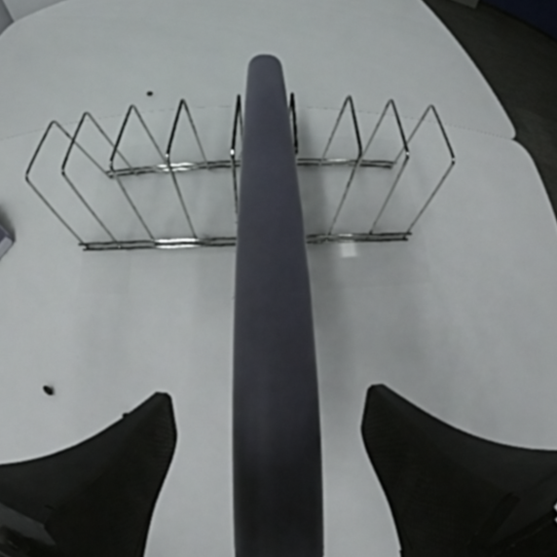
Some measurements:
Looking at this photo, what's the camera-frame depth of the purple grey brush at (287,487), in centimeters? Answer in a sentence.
Seen from the camera, the purple grey brush at (287,487) lies at a depth of 7.3 cm.
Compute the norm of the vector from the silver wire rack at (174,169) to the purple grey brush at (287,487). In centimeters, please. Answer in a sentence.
The distance separating the silver wire rack at (174,169) and the purple grey brush at (287,487) is roughly 27.6 cm.
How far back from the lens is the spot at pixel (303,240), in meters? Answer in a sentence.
The estimated depth of the spot at pixel (303,240) from the camera is 0.117 m.
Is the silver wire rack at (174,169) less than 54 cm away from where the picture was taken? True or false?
True
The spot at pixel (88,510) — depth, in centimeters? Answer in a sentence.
The spot at pixel (88,510) appears at a camera distance of 3.8 cm.
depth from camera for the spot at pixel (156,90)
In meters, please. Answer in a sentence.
Along the camera's viewing axis, the spot at pixel (156,90) is 0.307 m out.
